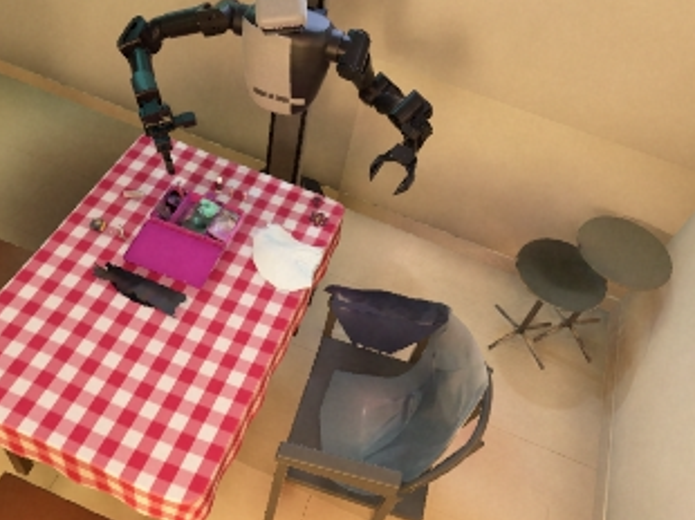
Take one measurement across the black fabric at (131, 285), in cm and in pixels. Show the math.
Real span ~ 30.1 cm
Edges: (94, 270), (179, 305)
Apparent span = sqrt((179 - 94)**2 + (305 - 270)**2) = 92 px
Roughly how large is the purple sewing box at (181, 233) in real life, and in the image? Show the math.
Real span ~ 28.1 cm
Edges: (150, 215), (219, 256)
Apparent span = sqrt((219 - 150)**2 + (256 - 215)**2) = 80 px
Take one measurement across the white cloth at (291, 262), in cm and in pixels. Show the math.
Real span ~ 23.4 cm
Edges: (253, 243), (313, 273)
Apparent span = sqrt((313 - 253)**2 + (273 - 243)**2) = 67 px
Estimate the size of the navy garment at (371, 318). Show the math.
Real span ~ 35.4 cm
Edges: (332, 310), (432, 332)
Apparent span = sqrt((432 - 332)**2 + (332 - 310)**2) = 102 px
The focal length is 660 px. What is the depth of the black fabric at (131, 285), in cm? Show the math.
Distance = focal length * real span / apparent span = 660 * 30.1 / 92 = 215.9 cm
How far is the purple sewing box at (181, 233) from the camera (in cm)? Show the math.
Distance = focal length * real span / apparent span = 660 * 28.1 / 80 = 231.8 cm
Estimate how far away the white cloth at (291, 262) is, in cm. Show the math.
Distance = focal length * real span / apparent span = 660 * 23.4 / 67 = 230.5 cm
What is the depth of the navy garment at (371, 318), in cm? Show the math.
Distance = focal length * real span / apparent span = 660 * 35.4 / 102 = 229.1 cm
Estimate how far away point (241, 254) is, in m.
2.238
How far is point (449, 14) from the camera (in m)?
2.576
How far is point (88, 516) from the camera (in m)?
1.938
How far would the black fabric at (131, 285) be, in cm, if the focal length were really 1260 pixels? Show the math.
Distance = focal length * real span / apparent span = 1260 * 30.1 / 92 = 412.2 cm
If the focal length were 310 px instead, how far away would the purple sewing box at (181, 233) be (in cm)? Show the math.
Distance = focal length * real span / apparent span = 310 * 28.1 / 80 = 108.9 cm
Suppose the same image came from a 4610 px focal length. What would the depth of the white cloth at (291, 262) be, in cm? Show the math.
Distance = focal length * real span / apparent span = 4610 * 23.4 / 67 = 1610.1 cm
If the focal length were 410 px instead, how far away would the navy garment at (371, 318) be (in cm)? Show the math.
Distance = focal length * real span / apparent span = 410 * 35.4 / 102 = 142.3 cm
